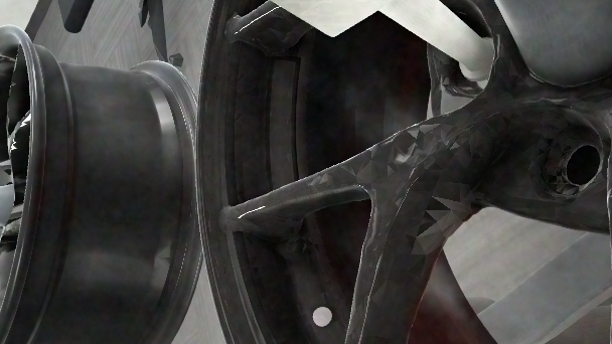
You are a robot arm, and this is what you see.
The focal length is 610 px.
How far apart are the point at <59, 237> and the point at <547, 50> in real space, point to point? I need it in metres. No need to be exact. 0.55
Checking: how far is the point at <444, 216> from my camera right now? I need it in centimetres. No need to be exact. 26
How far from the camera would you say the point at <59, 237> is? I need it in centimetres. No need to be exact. 64
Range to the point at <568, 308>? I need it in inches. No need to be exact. 22
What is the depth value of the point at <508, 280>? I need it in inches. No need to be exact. 53
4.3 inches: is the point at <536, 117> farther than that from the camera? Yes
